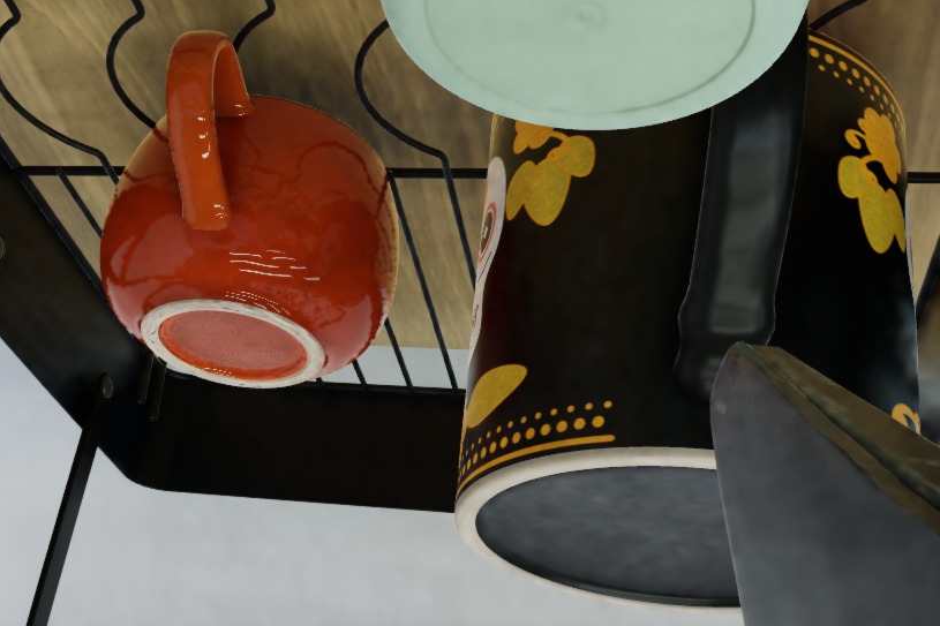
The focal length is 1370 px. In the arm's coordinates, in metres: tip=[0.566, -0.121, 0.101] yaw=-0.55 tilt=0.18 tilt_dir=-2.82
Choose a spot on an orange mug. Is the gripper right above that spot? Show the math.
Orange mug: at (219, 202)
Spot straight below the gripper: above the picture
Gap right in the picture ≈ -0.046 m
Gap up in the picture ≈ -0.163 m
Picture right, in the arm's axes = (cos(yaw), sin(yaw)) = (cos(-0.55), sin(-0.55)) = (0.853, -0.523)
Picture up, in the arm's axes = (-sin(yaw), cos(yaw)) = (0.523, 0.853)
Move = gap right · picture right + gap up · picture up = -0.046 · (0.853, -0.523) + (-0.163) · (0.523, 0.853) = (-0.124, -0.115) m
Target = tip + move = (0.566, -0.121) + (-0.124, -0.115) = (0.442, -0.236) m
Length of the move = √((-0.124)² + (-0.115)²) = 0.169 m
Lined up (within 0.02 m)? 0.169 ≥ 0.02, so no
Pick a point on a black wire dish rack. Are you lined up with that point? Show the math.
Black wire dish rack: at (38, 287)
Spot straight below the gripper: above the picture
Gap right in the picture ≈ -0.119 m
Gap up in the picture ≈ -0.270 m
Picture right, in the arm's axes = (cos(yaw), sin(yaw)) = (cos(-0.55), sin(-0.55)) = (0.853, -0.523)
Picture up, in the arm's axes = (-sin(yaw), cos(yaw)) = (0.523, 0.853)
Move = gap right · picture right + gap up · picture up = -0.119 · (0.853, -0.523) + (-0.270) · (0.523, 0.853) = (-0.243, -0.168) m
Target = tip + move = (0.566, -0.121) + (-0.243, -0.168) = (0.323, -0.289) m
Length of the move = √((-0.243)² + (-0.168)²) = 0.295 m
Lined up (within 0.02 m)? 0.295 ≥ 0.02, so no
